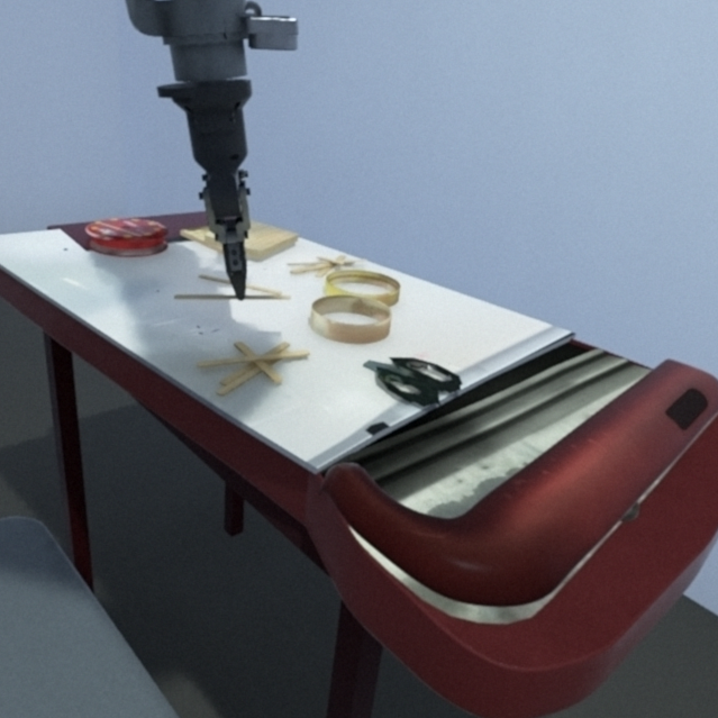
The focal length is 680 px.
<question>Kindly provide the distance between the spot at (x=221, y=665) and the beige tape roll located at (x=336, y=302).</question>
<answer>Roughly 28.8 inches</answer>
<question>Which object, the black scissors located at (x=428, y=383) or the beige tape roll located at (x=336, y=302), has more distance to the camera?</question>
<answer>The beige tape roll</answer>
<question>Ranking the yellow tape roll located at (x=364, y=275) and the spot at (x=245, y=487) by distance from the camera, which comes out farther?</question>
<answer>The yellow tape roll located at (x=364, y=275)</answer>
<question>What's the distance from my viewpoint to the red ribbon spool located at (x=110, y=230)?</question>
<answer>Roughly 35.8 inches</answer>
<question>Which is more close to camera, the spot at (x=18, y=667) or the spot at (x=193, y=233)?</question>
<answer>The spot at (x=18, y=667)</answer>
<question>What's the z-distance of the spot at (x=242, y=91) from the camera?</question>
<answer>Roughly 22.3 inches</answer>
